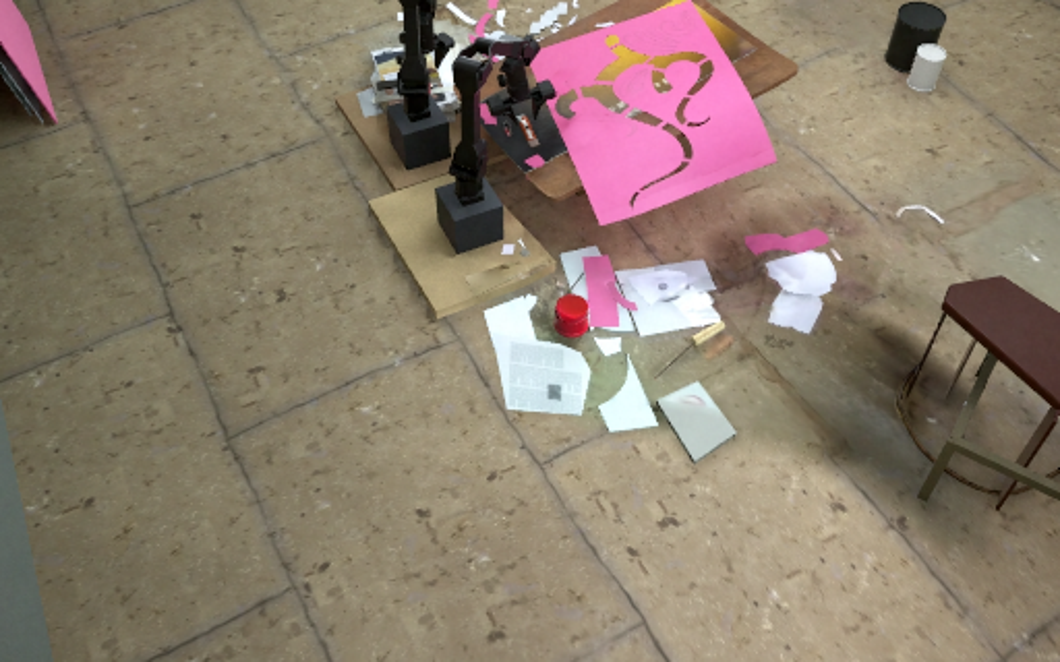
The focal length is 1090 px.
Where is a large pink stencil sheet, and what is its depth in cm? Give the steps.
Location: (611, 183)
Edges: (563, 142), (738, 75)
Apparent size = sqrt((738 - 563)**2 + (142 - 75)**2) = 187 px
Actual size ~ 52.9 cm
Distance from the camera = focal length * actual size / apparent size = 1090 * 52.9 / 187 = 308.3 cm
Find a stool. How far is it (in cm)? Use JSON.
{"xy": [980, 309], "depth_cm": 238.5}
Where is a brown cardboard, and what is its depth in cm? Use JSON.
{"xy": [481, 280], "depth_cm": 289.5}
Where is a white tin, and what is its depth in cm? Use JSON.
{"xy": [930, 58], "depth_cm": 338.5}
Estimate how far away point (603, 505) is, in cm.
250.4
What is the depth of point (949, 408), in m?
2.681
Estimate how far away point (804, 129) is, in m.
3.349
